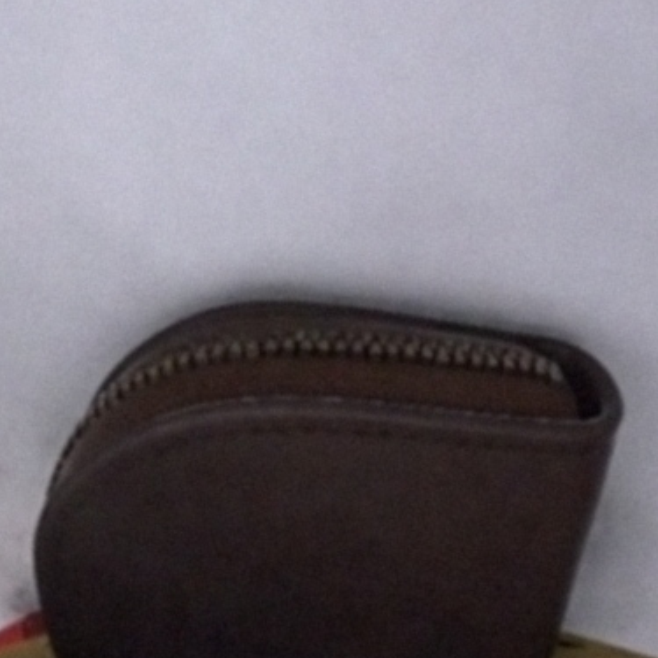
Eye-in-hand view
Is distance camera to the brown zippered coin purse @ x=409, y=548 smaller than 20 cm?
Yes.
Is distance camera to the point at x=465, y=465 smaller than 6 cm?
No.
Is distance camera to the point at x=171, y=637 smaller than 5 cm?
No.
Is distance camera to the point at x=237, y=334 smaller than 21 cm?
Yes.
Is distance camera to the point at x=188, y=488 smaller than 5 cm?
No.
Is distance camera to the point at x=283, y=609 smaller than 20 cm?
Yes.
